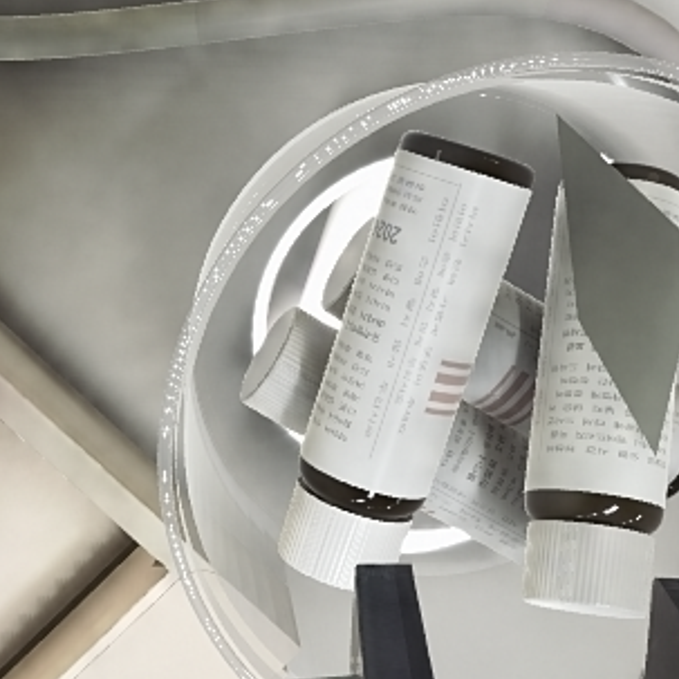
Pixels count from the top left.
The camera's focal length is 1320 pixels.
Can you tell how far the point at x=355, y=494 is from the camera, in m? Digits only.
0.221
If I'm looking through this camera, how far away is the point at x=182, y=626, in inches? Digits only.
9.7
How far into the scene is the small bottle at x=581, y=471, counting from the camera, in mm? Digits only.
221
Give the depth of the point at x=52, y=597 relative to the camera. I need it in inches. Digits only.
10.5
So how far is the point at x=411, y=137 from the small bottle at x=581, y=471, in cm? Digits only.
6.2
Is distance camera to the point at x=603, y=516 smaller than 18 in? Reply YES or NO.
YES
